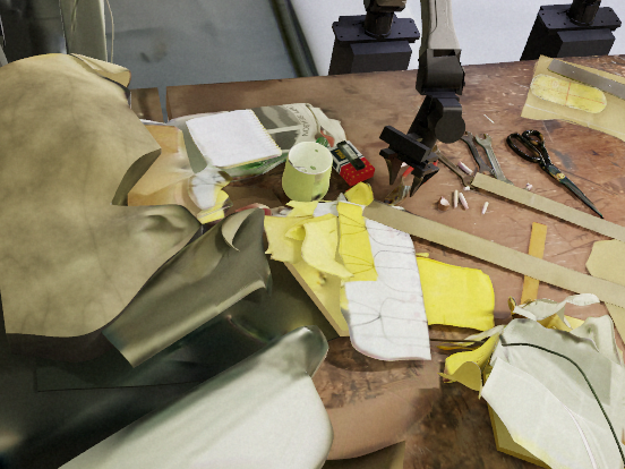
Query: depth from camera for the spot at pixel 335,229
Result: ~5.8 feet.
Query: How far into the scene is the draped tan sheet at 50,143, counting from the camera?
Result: ~5.5 feet.
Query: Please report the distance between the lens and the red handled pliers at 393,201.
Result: ~6.1 feet.
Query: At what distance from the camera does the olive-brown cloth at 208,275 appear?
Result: ~5.3 feet.
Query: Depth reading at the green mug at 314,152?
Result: ~6.0 feet.
